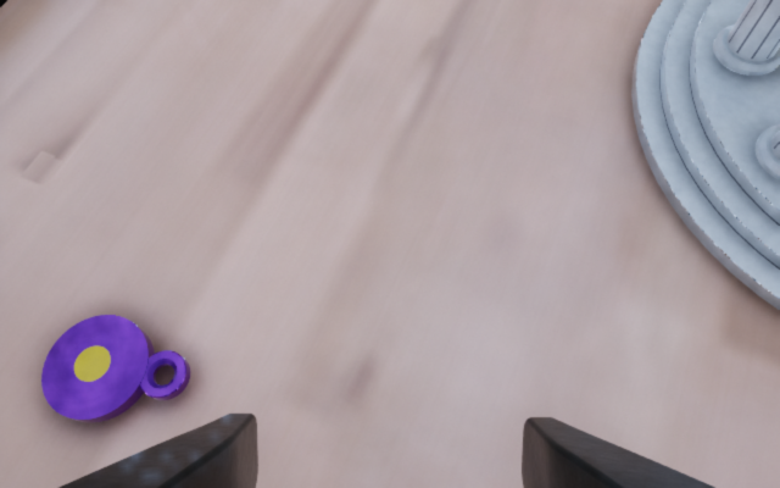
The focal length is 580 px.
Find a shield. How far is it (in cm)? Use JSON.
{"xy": [110, 355], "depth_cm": 20.6}
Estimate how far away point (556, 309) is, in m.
0.217
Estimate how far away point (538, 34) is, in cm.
28.1
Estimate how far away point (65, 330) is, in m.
0.223
